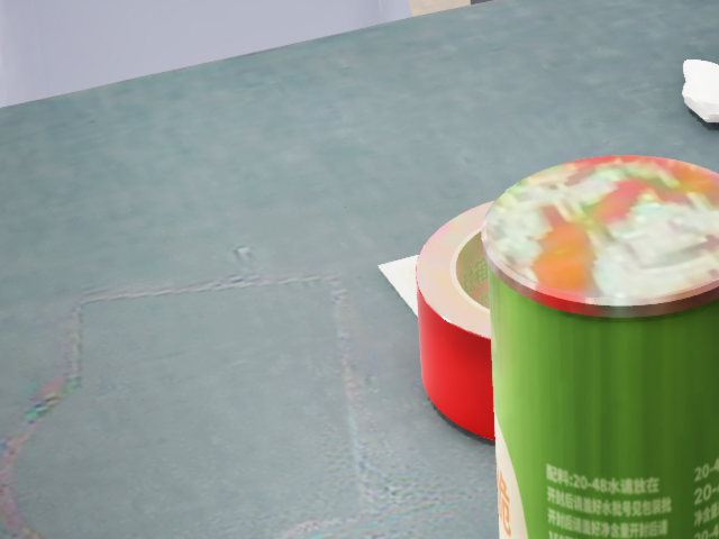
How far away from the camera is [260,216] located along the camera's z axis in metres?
1.06

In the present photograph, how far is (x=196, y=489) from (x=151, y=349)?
0.09 metres

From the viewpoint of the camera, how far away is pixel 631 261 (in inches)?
24.97

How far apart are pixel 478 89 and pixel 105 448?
29.4cm

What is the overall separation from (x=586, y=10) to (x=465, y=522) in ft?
1.27

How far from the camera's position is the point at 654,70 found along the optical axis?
1.15 m

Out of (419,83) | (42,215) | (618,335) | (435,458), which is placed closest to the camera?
(618,335)

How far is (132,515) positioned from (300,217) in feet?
0.66

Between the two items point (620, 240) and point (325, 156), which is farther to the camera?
point (325, 156)

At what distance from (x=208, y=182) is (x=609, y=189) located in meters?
0.45

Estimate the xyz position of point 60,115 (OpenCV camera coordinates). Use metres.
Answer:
(-0.133, -0.069, 1.150)

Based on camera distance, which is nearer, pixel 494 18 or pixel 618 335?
pixel 618 335

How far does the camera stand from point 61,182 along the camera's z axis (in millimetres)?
1099

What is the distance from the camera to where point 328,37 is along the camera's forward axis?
1.20m

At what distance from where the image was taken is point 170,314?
3.303 ft

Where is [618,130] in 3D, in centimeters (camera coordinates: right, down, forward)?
(11.1, -5.9, 110.6)

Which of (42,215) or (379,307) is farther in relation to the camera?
(42,215)

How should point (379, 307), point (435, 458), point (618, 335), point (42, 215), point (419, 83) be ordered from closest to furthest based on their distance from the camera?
point (618, 335)
point (435, 458)
point (379, 307)
point (42, 215)
point (419, 83)

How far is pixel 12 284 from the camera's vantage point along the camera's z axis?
1033mm

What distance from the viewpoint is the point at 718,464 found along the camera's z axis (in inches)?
25.73

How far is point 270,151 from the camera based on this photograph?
1111 mm

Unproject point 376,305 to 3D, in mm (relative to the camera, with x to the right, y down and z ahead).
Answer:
(7, 14, 1003)

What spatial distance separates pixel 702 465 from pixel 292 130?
0.50 metres
